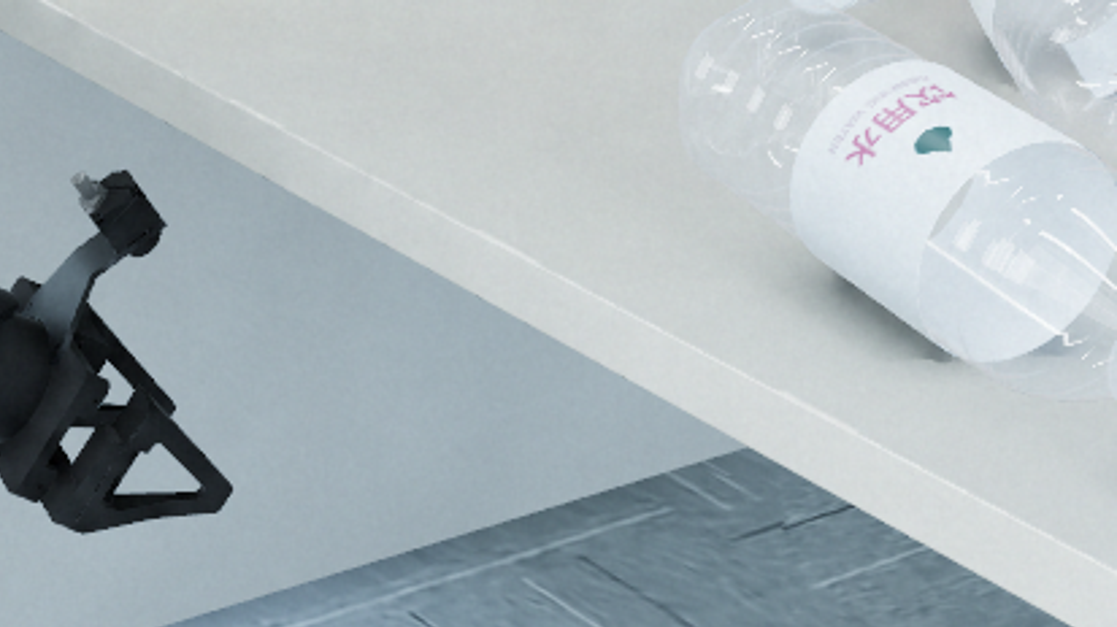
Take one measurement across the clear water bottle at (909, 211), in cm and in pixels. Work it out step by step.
Real size ~ 5.8 cm
Endpoints: (860, 289), (987, 91)
Apparent size = sqrt((987 - 860)**2 + (289 - 91)**2) = 235 px
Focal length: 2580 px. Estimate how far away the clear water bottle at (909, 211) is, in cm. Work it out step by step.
Distance from the camera = focal length * real size / apparent size = 2580 * 5.8 / 235 = 63.7 cm
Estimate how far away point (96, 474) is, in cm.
110.7
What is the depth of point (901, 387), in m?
0.628
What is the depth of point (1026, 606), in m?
2.099
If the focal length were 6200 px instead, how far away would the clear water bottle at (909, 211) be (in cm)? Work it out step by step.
Distance from the camera = focal length * real size / apparent size = 6200 * 5.8 / 235 = 153.0 cm
